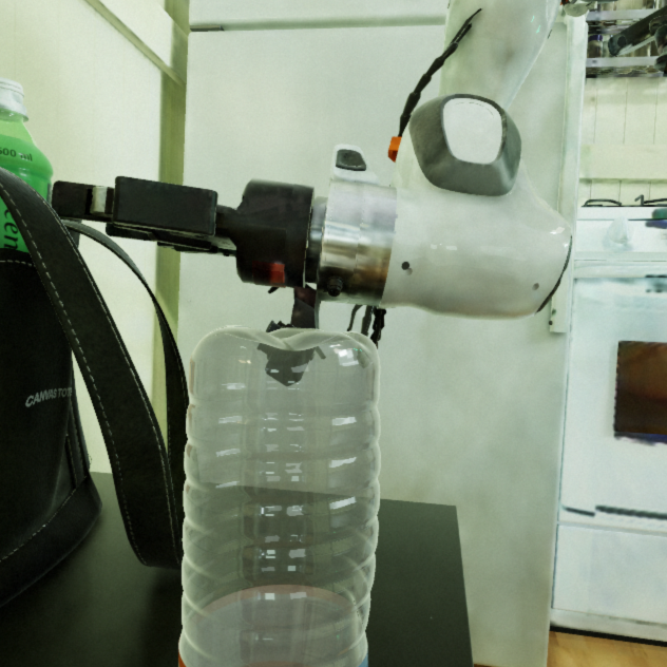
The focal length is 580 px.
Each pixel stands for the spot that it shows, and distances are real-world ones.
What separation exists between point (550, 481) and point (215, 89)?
926 millimetres

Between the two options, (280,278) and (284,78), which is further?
(284,78)

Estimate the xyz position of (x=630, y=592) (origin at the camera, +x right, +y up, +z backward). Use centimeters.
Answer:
(62.5, -54.4, -117.6)

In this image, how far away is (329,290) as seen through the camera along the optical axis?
1.274 feet

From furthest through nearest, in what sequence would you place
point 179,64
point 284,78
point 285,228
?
point 179,64 > point 284,78 > point 285,228

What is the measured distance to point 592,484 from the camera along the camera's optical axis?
1.199 meters

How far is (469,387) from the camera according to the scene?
39.72 inches

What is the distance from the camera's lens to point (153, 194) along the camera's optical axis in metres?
0.349

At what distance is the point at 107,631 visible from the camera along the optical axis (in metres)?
0.350

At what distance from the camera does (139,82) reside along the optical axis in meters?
1.055

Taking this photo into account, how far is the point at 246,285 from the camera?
1.084m

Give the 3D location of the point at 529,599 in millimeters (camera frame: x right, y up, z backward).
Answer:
(345, -470, -992)

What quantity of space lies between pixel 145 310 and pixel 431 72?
735 mm

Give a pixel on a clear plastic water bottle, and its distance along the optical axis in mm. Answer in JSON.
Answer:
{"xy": [268, 407], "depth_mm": 154}

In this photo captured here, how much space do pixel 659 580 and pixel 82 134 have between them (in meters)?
1.359

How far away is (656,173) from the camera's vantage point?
1.688 meters

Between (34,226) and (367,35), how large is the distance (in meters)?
0.897

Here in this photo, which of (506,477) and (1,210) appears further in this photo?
(506,477)
